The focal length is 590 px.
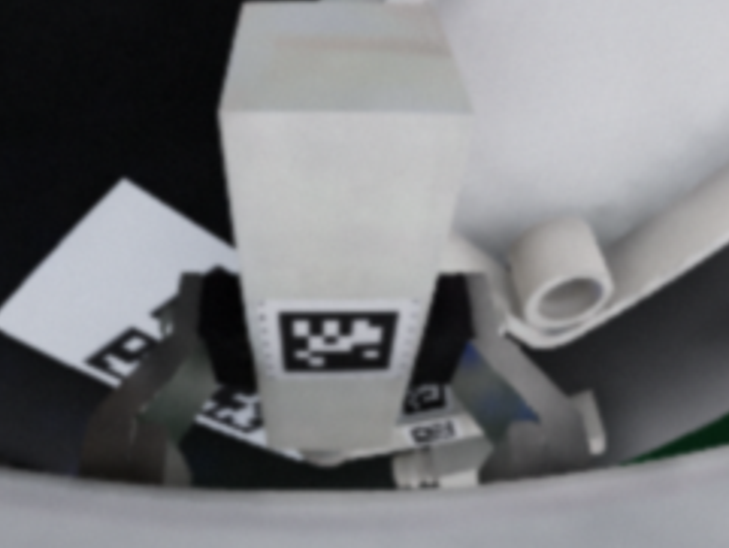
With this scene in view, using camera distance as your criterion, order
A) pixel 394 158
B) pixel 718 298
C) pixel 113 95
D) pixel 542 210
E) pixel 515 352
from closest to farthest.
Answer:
1. pixel 394 158
2. pixel 515 352
3. pixel 113 95
4. pixel 542 210
5. pixel 718 298

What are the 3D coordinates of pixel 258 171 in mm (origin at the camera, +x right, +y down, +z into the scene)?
(-13, -13, 71)

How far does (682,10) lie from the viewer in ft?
0.46

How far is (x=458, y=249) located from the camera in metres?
0.20

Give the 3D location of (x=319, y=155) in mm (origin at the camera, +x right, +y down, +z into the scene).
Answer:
(-5, -14, 70)

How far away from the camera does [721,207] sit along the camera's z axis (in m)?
0.18

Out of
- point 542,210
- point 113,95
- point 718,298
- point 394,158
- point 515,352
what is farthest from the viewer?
point 718,298

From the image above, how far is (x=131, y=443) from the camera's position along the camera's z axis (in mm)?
84

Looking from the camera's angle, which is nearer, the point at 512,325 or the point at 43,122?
the point at 43,122

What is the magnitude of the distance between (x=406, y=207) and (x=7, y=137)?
0.15 meters

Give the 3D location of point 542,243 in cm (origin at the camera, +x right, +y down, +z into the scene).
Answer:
(6.1, -0.9, 19.6)

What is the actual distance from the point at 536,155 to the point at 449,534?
0.439 ft

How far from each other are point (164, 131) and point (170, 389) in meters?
0.10

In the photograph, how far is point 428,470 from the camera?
34.2 centimetres

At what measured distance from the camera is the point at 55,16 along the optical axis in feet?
0.44

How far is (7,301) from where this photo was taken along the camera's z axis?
22.7 centimetres

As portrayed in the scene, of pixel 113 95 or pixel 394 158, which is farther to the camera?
pixel 113 95

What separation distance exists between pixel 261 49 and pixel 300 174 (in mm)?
18

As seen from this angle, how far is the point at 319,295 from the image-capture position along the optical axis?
92 millimetres

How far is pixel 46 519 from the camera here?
6.8 cm

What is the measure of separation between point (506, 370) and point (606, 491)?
0.094 feet

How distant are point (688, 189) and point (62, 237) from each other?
0.762 feet
